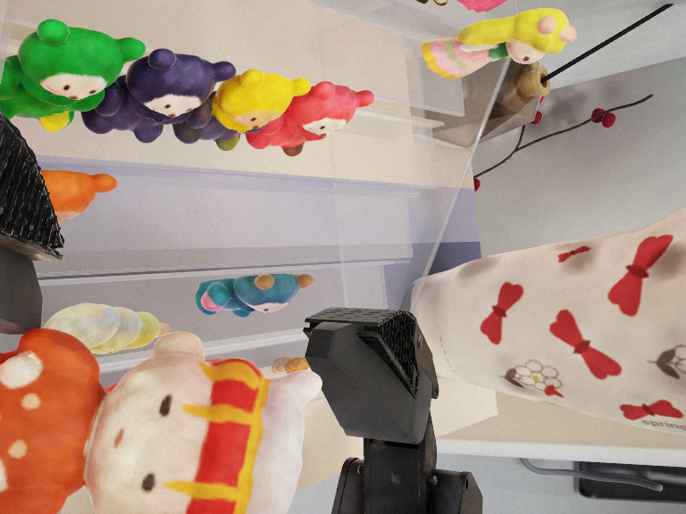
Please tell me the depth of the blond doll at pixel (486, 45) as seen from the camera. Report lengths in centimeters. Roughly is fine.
44 centimeters.
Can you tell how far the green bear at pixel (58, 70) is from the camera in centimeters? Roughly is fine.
26 centimeters.
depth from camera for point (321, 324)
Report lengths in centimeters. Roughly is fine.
25 centimeters.
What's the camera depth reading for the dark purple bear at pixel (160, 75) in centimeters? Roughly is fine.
29 centimeters.
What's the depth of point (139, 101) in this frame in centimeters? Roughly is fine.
30 centimeters.
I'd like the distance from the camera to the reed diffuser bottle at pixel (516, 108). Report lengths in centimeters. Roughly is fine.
63 centimeters.
